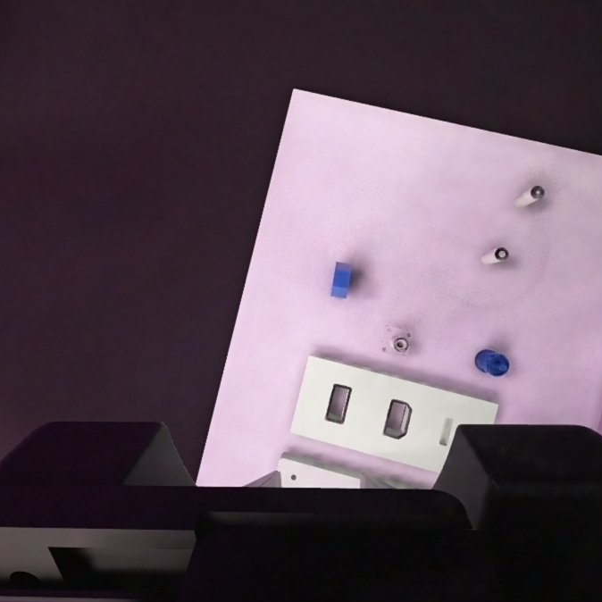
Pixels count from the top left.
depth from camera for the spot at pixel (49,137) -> ~24.2 centimetres
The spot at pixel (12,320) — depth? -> ~24.5 centimetres
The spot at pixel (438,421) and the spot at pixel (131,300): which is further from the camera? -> the spot at pixel (131,300)
